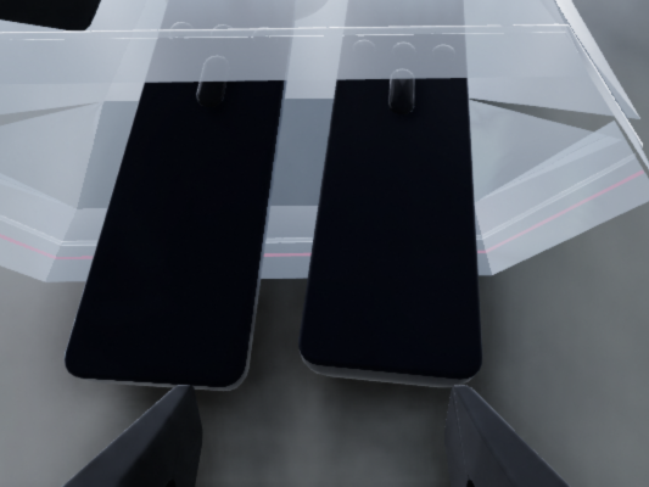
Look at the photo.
| range to the surface at column 466, row 224 | 10.8 cm |
| range to the surface at column 453, row 463 | 8.3 cm |
| range to the surface at column 192, row 174 | 11.4 cm |
| range to the surface at column 334, row 190 | 11.3 cm |
| range to the surface at column 118, row 291 | 10.2 cm |
